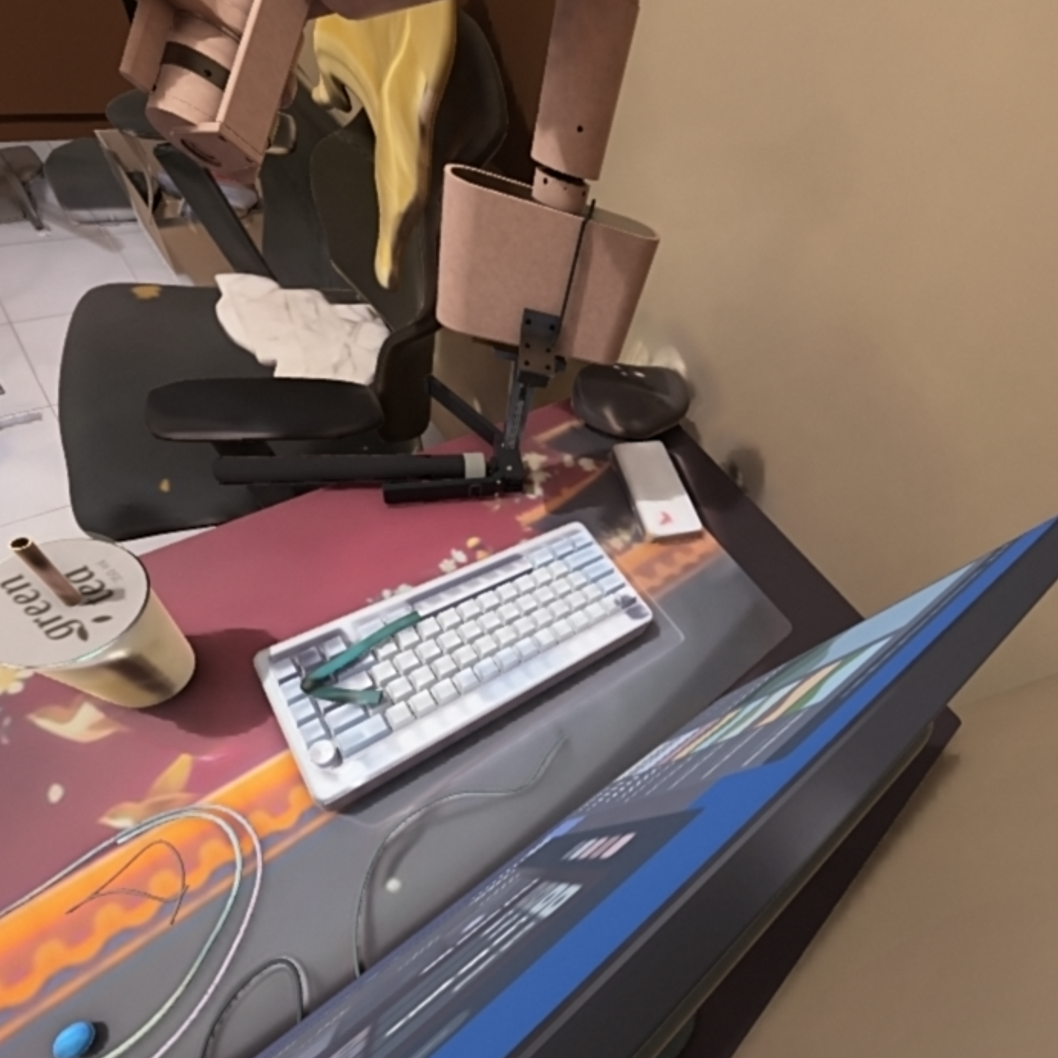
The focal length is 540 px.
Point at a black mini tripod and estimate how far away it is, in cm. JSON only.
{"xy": [507, 466], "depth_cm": 57.2}
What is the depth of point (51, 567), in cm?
29.3
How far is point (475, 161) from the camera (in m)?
0.517
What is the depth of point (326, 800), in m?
0.376
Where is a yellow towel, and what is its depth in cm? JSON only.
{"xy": [406, 68], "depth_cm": 46.9}
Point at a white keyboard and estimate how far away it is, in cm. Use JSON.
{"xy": [476, 608], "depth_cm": 47.4}
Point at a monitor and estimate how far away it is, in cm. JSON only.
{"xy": [475, 1035], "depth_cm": 11.5}
